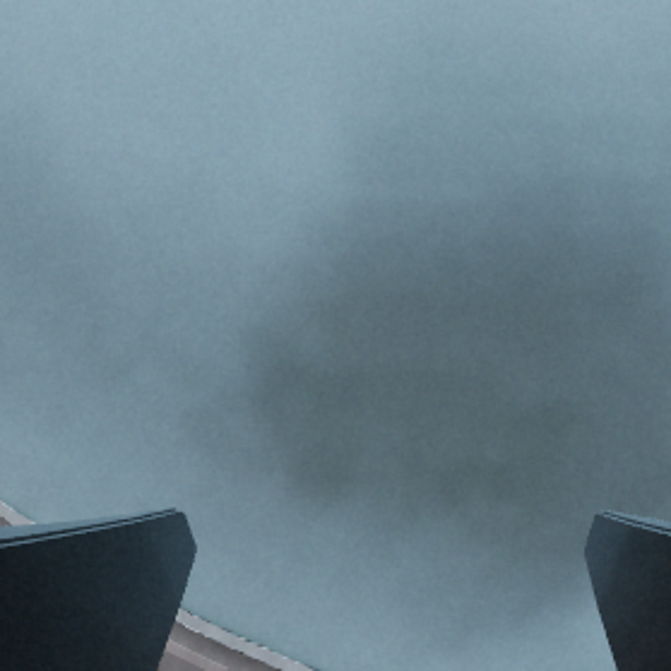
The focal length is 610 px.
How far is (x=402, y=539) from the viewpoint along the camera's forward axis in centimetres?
21.1

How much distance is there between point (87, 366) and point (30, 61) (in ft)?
0.368

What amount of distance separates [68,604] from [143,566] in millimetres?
22

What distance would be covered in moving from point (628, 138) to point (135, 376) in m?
0.176

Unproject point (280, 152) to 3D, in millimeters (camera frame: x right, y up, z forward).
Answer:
(-15, 47, 154)

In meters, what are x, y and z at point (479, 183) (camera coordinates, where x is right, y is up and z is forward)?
(0.034, 0.036, 0.140)

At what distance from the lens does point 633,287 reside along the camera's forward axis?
13.9cm

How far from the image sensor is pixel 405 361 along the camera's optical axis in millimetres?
173

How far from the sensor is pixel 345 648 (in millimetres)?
265

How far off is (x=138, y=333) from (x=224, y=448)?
51mm

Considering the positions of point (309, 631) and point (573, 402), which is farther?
point (309, 631)

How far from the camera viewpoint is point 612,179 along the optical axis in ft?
0.422

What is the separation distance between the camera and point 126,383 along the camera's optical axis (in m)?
0.218

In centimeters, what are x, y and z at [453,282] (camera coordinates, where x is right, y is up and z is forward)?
(3.0, 1.4, 15.6)

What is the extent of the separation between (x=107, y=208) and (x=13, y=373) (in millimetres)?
109

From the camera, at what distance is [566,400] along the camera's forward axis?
0.162 m

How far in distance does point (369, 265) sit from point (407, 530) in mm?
100

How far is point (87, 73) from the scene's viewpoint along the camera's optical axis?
16.0 centimetres

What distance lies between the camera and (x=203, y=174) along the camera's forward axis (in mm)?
164
